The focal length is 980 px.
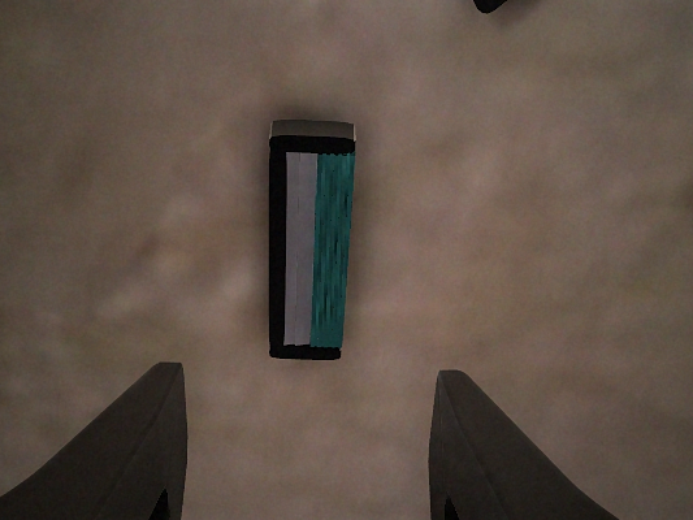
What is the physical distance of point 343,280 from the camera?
0.452 ft

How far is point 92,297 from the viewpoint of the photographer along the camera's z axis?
0.477 ft

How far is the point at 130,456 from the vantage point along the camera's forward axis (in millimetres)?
85

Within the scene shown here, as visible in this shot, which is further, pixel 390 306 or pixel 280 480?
pixel 280 480

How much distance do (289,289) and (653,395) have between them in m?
0.065

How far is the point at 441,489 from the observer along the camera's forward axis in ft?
0.353

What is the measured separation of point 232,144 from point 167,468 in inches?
1.79

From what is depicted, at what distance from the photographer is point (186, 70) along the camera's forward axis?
12.1 cm

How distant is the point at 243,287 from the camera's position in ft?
0.474

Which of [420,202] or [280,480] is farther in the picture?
[280,480]

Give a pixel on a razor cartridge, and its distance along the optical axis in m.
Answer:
[313, 333], 0.145 m

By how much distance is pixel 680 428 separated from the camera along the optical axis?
0.166 metres

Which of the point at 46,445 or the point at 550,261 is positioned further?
the point at 46,445

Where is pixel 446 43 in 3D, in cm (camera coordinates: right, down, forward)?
(1.2, -2.6, 11.9)

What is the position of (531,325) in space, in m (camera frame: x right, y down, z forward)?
(0.028, 0.010, 0.150)

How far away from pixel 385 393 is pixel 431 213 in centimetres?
3.7

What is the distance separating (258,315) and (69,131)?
40 millimetres

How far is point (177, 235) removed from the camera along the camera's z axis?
0.138m
